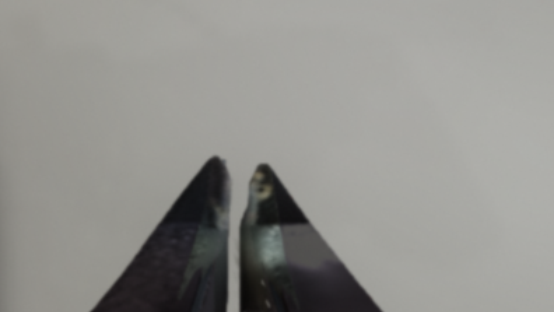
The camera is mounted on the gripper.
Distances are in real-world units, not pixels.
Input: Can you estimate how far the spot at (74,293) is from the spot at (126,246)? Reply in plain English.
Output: Around 2.1 cm, point to point.
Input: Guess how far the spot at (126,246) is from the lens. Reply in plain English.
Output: Roughly 18.5 cm.
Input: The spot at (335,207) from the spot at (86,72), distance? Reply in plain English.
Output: Best guess: 10.1 cm.
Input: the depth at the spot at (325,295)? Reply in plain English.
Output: Around 6.4 cm.
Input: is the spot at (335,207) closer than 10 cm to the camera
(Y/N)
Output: N.
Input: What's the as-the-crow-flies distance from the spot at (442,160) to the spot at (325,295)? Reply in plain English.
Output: That's roughly 14.6 cm.
